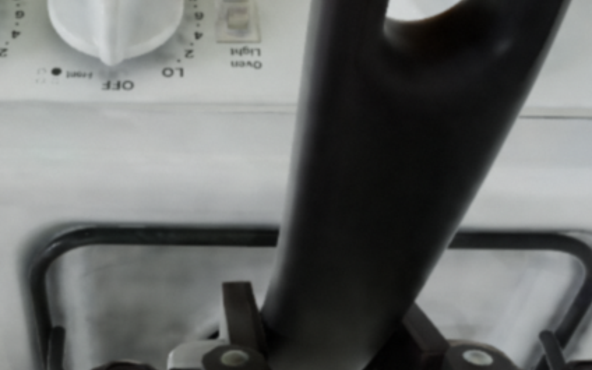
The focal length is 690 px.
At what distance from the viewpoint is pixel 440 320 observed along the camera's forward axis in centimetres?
33.8

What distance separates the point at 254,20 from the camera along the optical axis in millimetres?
279

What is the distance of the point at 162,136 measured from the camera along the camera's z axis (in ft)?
0.799

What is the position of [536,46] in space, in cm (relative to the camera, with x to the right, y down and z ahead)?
(2.8, -1.6, 9.0)

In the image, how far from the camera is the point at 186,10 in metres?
0.278

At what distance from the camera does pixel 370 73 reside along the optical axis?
89 millimetres

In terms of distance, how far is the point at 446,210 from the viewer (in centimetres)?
10.7

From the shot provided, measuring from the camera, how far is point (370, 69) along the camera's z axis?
0.290ft

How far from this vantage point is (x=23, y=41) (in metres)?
0.256

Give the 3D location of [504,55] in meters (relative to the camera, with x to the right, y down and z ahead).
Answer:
(0.024, -0.015, 0.091)

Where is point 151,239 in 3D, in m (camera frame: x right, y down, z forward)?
(-0.054, 0.020, 0.250)

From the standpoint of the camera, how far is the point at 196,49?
0.876 feet
